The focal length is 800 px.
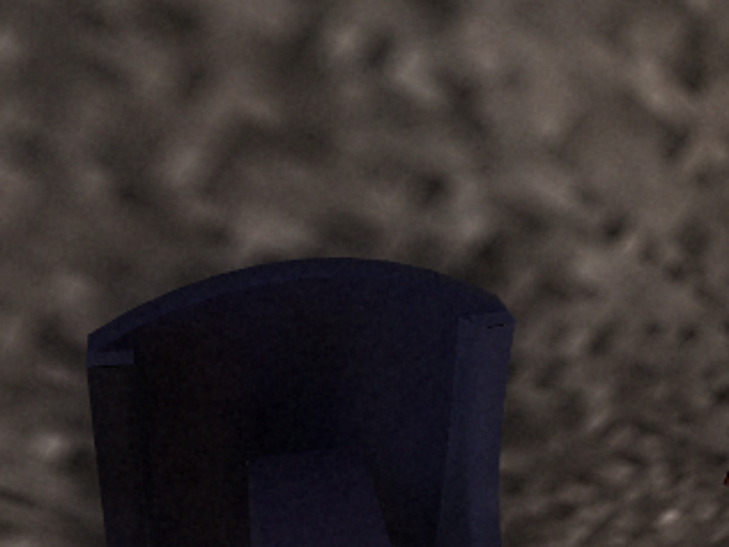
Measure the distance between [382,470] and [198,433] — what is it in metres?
0.02

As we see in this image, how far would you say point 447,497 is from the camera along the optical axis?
9.1 cm

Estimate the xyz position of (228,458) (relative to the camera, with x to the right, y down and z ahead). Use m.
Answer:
(-0.014, 0.019, 0.080)

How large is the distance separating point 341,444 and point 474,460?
15 millimetres

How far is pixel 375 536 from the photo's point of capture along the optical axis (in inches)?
2.96

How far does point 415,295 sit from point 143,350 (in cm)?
2.6

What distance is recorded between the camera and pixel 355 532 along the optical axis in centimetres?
7.5

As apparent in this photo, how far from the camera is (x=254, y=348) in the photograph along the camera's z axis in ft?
0.24

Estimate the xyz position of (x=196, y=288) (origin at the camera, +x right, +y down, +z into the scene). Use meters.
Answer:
(-0.015, 0.001, 0.071)

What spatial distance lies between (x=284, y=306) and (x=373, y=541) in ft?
0.08

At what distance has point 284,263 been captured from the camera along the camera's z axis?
73 millimetres

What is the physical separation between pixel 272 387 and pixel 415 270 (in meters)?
0.02

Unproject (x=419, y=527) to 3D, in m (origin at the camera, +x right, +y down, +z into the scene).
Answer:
(0.007, 0.031, 0.094)

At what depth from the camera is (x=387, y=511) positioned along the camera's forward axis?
91 mm

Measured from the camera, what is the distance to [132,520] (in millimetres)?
77

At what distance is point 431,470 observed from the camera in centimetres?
8.9

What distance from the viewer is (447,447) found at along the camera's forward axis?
87 millimetres
